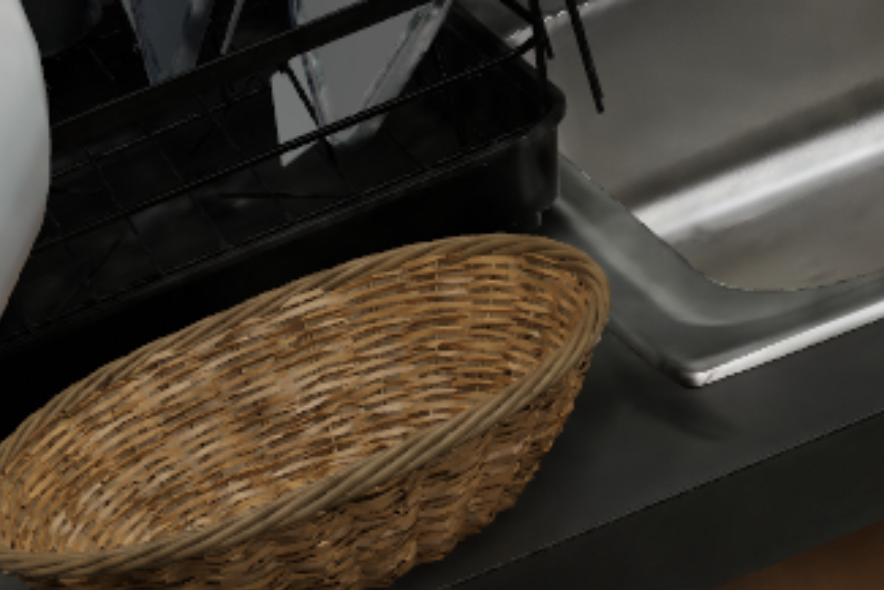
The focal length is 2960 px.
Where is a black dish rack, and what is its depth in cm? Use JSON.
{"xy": [102, 118], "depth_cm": 107.4}
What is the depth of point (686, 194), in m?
1.417
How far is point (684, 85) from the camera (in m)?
1.397
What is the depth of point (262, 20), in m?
1.448
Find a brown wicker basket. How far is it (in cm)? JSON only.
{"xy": [335, 401], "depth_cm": 104.2}
